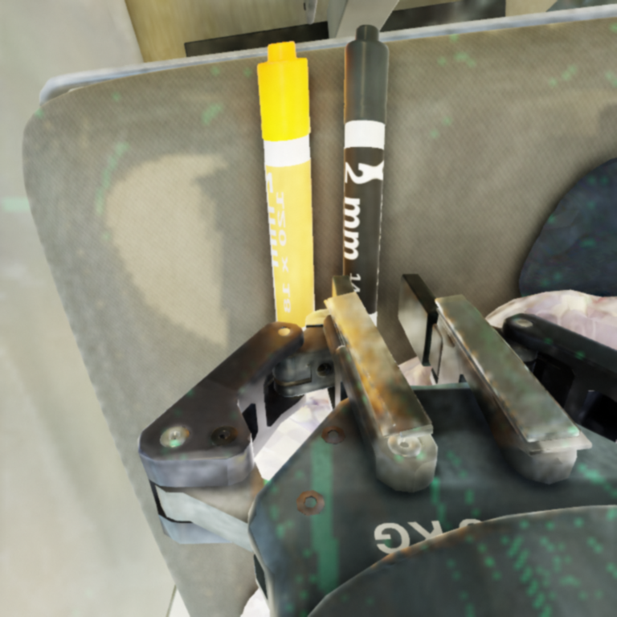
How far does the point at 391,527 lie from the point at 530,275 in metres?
0.152

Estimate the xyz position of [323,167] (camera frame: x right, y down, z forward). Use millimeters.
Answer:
(6, -57, 162)

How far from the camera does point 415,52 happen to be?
152mm

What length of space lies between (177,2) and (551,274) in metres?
0.896

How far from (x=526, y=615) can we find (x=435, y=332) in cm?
10.3

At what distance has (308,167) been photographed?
0.503 ft

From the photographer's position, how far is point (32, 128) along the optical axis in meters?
0.165

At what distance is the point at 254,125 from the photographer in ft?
0.509

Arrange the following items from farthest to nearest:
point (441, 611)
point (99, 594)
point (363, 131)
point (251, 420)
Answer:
point (99, 594) → point (363, 131) → point (251, 420) → point (441, 611)

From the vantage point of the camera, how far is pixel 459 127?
15.7 centimetres

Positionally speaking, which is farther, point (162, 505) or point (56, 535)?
point (56, 535)

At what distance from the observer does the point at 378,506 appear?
0.070 meters

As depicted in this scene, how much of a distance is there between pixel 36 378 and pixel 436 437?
14.28 inches

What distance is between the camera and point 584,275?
0.167 m

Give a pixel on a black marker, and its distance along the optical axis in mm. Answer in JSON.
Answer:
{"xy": [360, 77], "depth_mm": 136}

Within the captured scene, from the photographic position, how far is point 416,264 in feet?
0.597

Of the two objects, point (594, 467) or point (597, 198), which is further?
point (597, 198)

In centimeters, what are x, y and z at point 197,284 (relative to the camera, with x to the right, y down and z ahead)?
(-5.1, -1.1, 18.4)
